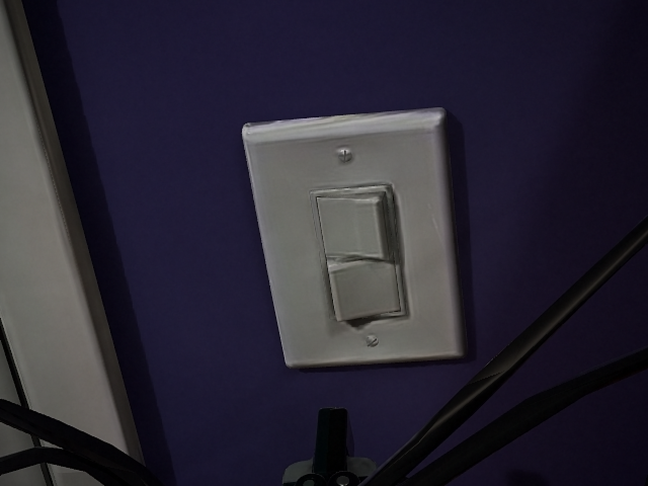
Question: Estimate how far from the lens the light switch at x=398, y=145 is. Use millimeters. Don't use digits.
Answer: Five hundred seventy-five millimetres.

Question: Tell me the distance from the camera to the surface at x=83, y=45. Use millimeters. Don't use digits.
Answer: Five hundred sixty-seven millimetres.

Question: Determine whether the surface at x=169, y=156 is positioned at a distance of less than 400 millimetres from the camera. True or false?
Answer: False.

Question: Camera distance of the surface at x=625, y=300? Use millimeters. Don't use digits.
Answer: Six hundred twenty-five millimetres.

